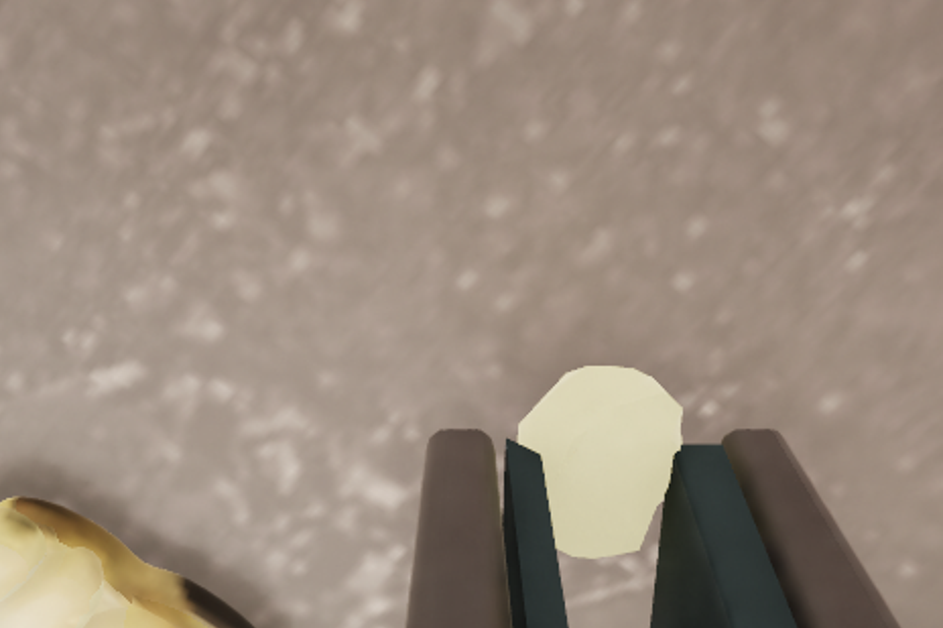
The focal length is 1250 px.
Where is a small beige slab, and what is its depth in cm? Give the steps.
Location: (600, 421)
Endpoints: (600, 366), (600, 556)
Apparent size = 556 - 366 = 190 px
True size ≈ 1.2 cm
Distance = focal length * true size / apparent size = 1250 * 1.2 / 190 = 7.9 cm
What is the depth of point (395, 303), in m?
0.103
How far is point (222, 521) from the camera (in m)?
0.113
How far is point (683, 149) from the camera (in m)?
0.096
